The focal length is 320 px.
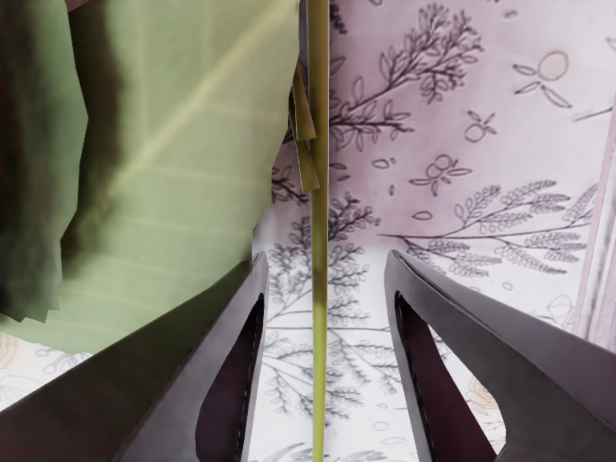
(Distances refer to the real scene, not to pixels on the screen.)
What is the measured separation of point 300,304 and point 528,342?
0.279ft

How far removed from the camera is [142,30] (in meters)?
0.07

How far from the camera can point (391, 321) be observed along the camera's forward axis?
9.8 centimetres

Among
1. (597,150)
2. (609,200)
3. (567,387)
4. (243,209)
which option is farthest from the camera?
(609,200)

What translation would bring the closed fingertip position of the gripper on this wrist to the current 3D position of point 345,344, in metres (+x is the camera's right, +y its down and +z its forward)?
(0.009, 0.033, 0.026)

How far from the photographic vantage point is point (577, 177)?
0.11 metres

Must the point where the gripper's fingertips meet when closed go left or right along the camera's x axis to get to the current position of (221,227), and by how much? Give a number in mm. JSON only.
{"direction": "left", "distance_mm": 29}

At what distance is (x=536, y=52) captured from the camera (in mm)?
94

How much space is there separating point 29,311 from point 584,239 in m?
0.19

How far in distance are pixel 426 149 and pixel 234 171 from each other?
0.209 feet

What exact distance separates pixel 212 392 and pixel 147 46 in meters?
0.08

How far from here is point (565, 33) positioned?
93 millimetres

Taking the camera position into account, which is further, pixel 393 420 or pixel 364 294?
pixel 393 420

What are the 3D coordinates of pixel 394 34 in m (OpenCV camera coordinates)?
(0.025, -0.057, 0.093)

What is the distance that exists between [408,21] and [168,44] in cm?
6.7

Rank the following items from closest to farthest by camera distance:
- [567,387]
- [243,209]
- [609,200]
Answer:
[567,387] < [243,209] < [609,200]

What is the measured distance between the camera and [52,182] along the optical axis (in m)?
0.08

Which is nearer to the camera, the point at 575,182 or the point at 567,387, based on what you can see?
the point at 567,387

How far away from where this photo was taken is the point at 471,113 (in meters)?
0.10

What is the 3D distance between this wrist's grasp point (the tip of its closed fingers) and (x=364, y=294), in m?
0.03

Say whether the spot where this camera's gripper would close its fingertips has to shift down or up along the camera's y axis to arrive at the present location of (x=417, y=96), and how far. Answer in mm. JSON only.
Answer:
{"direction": "up", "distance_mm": 54}

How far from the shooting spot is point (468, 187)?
0.11 metres

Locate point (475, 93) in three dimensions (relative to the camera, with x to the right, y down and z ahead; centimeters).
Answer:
(5.1, -4.2, 9.8)

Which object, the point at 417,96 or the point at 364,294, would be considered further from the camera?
the point at 364,294

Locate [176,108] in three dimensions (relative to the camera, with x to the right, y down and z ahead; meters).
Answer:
(-0.028, -0.026, 0.069)

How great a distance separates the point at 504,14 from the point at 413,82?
0.03 m

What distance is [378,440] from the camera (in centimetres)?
14.7
